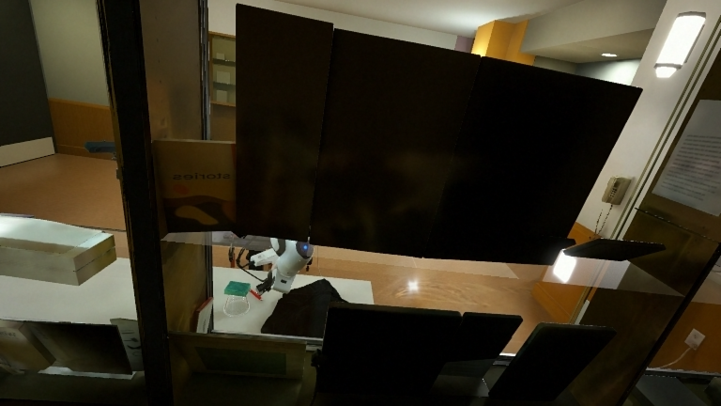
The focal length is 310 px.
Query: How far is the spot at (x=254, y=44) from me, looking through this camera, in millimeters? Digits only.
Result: 468
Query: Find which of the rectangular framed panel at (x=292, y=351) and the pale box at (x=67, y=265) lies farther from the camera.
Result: rectangular framed panel
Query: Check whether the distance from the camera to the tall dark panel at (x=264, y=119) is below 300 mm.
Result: No.
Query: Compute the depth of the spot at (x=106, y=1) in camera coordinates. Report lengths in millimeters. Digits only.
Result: 434
